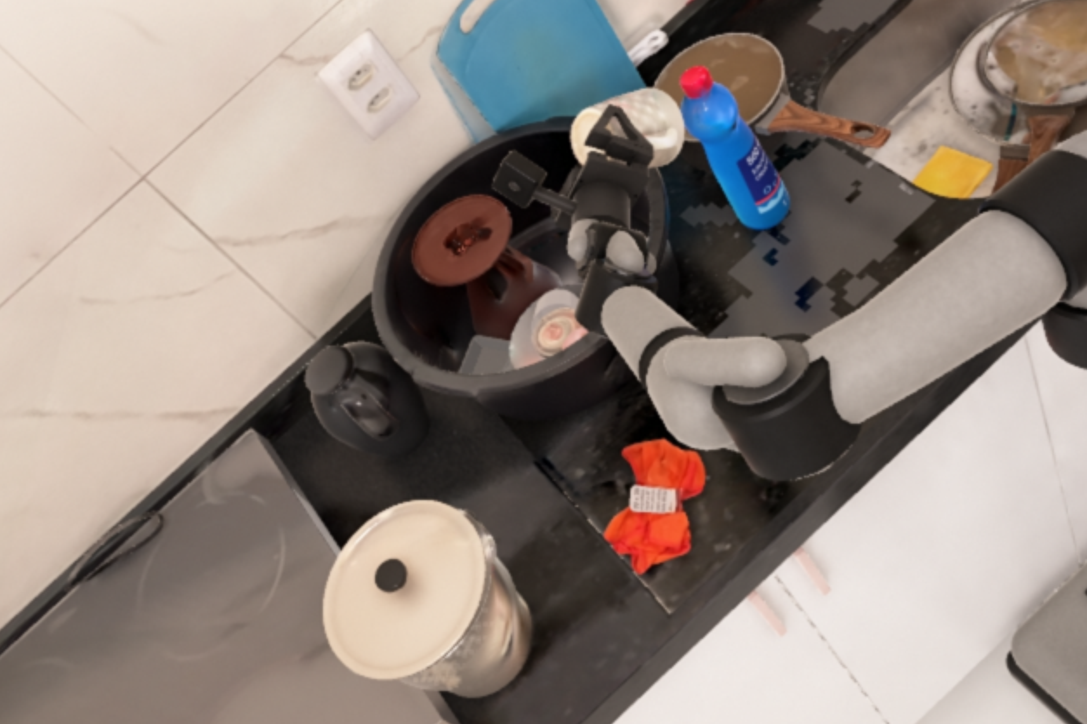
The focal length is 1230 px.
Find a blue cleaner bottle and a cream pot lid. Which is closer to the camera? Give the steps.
Blue cleaner bottle: pixel (763, 200), depth ≈ 145.8 cm
Cream pot lid: pixel (403, 552), depth ≈ 123.3 cm
Compare the depths: 123.3 < 145.8
Closer to the camera: cream pot lid
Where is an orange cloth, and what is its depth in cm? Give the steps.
Pixel: (658, 521)
Edges: (640, 574), (668, 442)
Size in the image = √((668 - 640)² + (574 - 442)²) = 135 px
True size ≈ 15.5 cm
Distance = focal length × true size / size in the image = 1230 × 15.5 / 135 = 141.2 cm
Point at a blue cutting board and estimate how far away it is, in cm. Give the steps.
Pixel: (559, 19)
Edges: (461, 89), (600, 9)
Size in the image = √((600 - 461)² + (89 - 9)²) = 160 px
True size ≈ 20.8 cm
Distance = focal length × true size / size in the image = 1230 × 20.8 / 160 = 159.9 cm
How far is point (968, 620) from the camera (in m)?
1.768
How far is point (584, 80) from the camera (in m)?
1.596
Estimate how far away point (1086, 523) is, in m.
1.814
